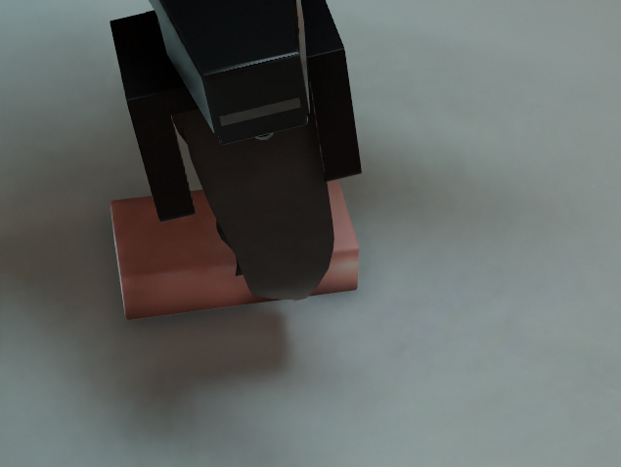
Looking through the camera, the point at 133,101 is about 25.8 centimeters away.
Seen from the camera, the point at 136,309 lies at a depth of 34.7 centimeters.
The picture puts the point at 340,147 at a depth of 27.6 centimeters.
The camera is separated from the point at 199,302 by 34.9 centimeters.
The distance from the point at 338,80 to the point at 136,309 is 10.4 centimeters.
